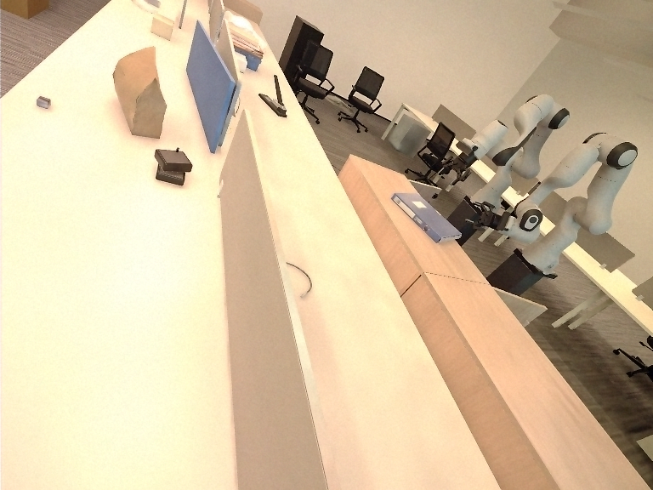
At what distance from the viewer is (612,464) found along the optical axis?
2.983ft

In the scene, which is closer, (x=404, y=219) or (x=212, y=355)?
(x=212, y=355)

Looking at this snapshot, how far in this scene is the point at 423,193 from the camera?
222.4 cm

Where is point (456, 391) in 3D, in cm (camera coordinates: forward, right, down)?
(101.4, 40.7, 46.0)

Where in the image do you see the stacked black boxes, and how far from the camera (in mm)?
(171, 159), 1108 mm

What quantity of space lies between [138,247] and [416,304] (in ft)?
3.073

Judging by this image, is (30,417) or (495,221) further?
(495,221)

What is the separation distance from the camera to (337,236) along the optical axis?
4.583 feet

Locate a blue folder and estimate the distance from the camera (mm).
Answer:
[433,220], 1551 mm

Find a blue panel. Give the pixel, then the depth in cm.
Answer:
(211, 98), 145.6 cm

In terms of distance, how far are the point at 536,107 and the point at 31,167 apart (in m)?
1.951

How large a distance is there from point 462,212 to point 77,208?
1.991 m

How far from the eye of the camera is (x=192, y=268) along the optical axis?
0.903 meters

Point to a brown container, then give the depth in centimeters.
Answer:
(136, 83), 116.4 centimeters

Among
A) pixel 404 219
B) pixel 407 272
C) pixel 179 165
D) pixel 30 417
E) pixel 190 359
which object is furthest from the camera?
pixel 404 219

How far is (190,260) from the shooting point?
3.012 ft

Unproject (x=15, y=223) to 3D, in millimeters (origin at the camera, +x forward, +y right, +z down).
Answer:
(754, -724, -51)

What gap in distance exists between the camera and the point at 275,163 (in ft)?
5.341

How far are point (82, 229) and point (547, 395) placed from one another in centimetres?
141.9

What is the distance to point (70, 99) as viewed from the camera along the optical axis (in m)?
1.204

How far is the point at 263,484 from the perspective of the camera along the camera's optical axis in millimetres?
496
